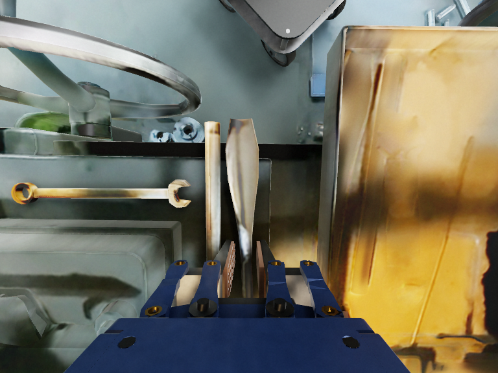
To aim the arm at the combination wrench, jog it 11.8 centimetres to the left and 4.9 centimetres up.
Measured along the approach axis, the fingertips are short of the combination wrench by 1.1 centimetres.
